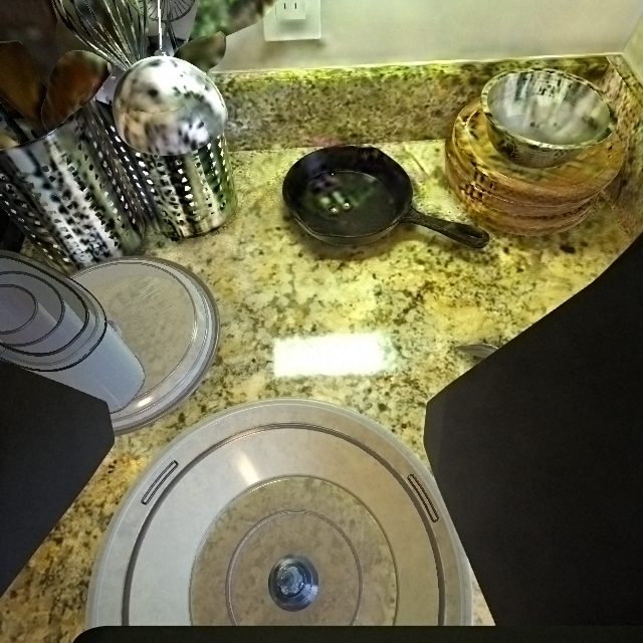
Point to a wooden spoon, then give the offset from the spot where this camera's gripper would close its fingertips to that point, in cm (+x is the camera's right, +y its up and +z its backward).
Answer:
(70,90), offset (-19.3, 21.3, -26.9)

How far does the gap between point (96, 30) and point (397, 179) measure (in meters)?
0.355

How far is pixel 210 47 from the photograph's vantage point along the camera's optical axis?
395mm

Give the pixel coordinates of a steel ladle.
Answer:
(178, 94)

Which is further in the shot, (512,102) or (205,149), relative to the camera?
(512,102)

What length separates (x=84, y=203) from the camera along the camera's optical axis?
455 mm

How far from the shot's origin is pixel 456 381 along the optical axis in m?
0.085

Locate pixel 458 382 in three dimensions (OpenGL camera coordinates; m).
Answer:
(0.025, -0.011, -0.084)

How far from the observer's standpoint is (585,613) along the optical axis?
0.048 metres

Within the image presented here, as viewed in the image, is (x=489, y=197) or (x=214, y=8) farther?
(x=489, y=197)

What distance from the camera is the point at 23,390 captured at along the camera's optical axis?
0.256 ft

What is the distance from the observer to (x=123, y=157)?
1.543 ft

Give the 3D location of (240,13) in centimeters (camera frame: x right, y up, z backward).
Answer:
(-6.8, 25.9, -38.7)

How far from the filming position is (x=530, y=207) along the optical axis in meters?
0.511

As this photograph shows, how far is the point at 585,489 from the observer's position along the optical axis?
47mm

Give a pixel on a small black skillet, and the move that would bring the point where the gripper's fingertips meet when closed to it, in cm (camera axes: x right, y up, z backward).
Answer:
(360, 188), offset (6.3, 19.8, -49.3)

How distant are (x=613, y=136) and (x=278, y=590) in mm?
589

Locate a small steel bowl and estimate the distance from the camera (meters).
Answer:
(561,110), 0.532 meters

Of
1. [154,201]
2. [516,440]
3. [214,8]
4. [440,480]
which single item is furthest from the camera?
[154,201]
